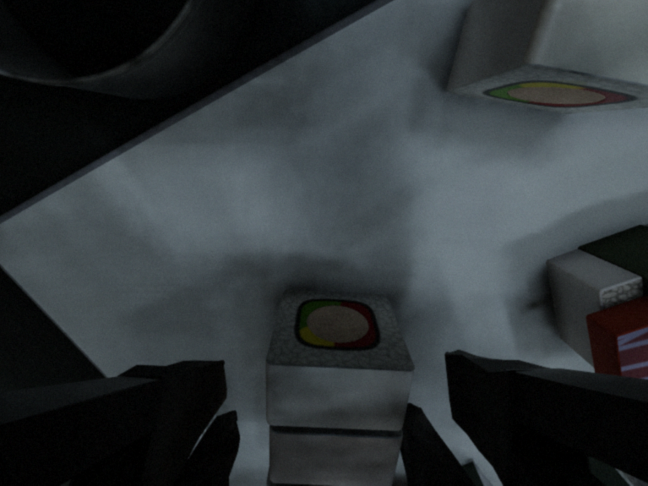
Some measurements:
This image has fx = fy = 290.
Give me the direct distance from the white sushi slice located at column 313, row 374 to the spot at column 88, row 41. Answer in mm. 113 mm.
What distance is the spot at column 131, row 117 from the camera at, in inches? 3.7 in.
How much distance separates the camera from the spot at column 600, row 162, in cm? 9.0 cm.
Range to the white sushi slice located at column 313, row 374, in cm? 7.2 cm.
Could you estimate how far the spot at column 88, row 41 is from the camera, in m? 0.086 m.
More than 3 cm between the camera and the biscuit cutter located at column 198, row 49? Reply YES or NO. YES.
